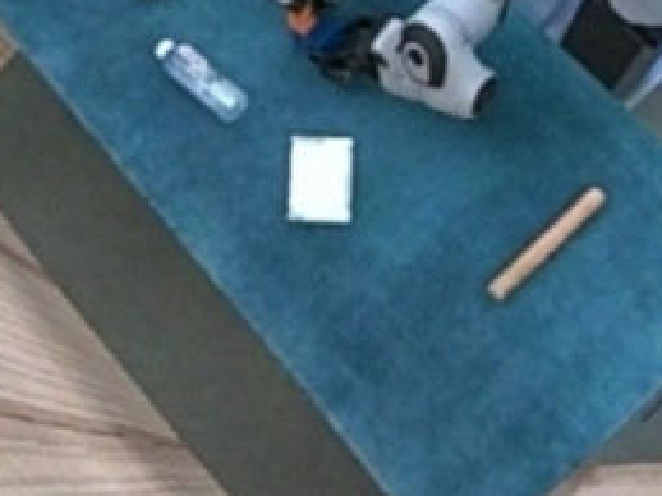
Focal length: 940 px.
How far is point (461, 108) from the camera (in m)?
1.408
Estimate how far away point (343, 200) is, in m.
1.539
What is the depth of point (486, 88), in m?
1.394
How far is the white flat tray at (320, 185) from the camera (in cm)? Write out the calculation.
Actual size ≈ 14.3 cm
Edges: (318, 221), (322, 138)
Apparent size = √((322 - 318)² + (221 - 138)²) = 83 px
Depth = focal length × actual size / apparent size = 940 × 14.3 / 83 = 162.0 cm
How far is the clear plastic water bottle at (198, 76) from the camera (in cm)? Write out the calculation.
Actual size ≈ 16.6 cm
Edges: (166, 49), (240, 112)
Apparent size = √((240 - 166)² + (112 - 49)²) = 97 px
Depth = focal length × actual size / apparent size = 940 × 16.6 / 97 = 160.9 cm
